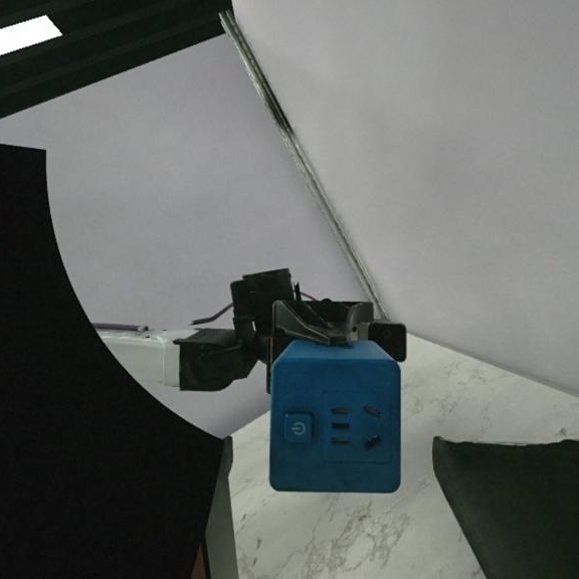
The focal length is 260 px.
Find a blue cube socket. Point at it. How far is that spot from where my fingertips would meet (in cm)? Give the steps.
Where the fingertips would meet: pixel (330, 435), depth ≈ 10.8 cm
Blue cube socket: pixel (357, 449), depth ≈ 11.6 cm
Ahead = object depth − fingertip depth = 11.6 − 10.8 = 0.8 cm
Right of the fingertips ≈ 1.2 cm
Down from the fingertips ≈ 1.1 cm
Straight-line distance = √(ahead² + right² + down²) = √(0.8² + 1.2² + 1.1²) = 1.8 cm
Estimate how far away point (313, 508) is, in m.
0.32
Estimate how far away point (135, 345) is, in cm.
29.2
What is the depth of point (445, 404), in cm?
37.1
